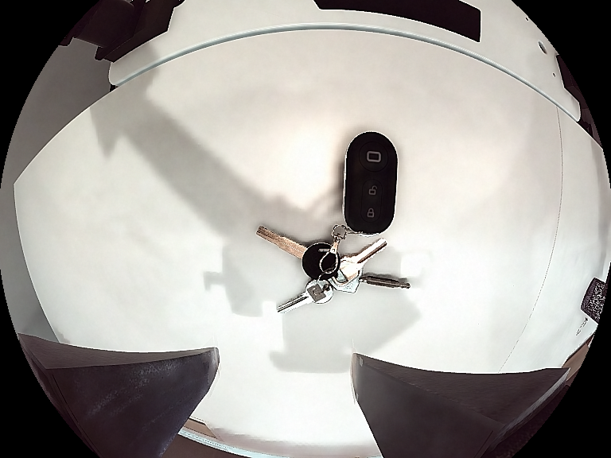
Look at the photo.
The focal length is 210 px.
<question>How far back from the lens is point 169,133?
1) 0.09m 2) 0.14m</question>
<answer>2</answer>
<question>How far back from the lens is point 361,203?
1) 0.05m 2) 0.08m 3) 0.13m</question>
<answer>3</answer>
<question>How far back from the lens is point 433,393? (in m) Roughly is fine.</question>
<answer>0.03m</answer>
